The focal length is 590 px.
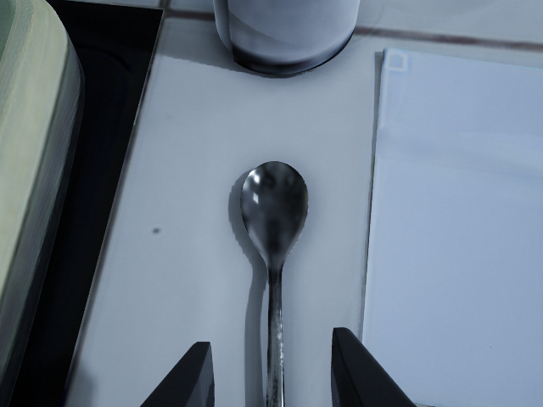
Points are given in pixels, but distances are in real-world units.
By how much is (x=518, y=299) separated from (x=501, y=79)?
9.8cm

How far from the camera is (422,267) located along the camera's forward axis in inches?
8.72

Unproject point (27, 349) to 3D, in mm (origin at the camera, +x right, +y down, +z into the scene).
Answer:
(-87, 52, 211)

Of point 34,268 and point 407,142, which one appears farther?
point 407,142

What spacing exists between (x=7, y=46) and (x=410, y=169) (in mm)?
153

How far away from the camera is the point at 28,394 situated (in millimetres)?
204

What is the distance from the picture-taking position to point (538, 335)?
0.692 ft

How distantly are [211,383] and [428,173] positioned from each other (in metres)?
0.15

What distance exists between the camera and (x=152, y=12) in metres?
0.28

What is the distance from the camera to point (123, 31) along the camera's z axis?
27.0cm

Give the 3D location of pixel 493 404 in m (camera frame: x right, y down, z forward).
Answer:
(0.075, 0.068, 0.201)

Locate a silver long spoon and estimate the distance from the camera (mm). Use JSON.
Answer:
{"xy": [278, 206], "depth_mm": 231}

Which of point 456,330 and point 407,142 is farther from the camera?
point 407,142

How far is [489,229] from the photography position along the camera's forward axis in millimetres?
228

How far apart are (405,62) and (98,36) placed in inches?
5.44

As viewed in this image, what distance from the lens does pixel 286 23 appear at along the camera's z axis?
0.745 ft

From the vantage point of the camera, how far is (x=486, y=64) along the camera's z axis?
26.0cm

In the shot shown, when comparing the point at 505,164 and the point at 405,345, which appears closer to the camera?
the point at 405,345
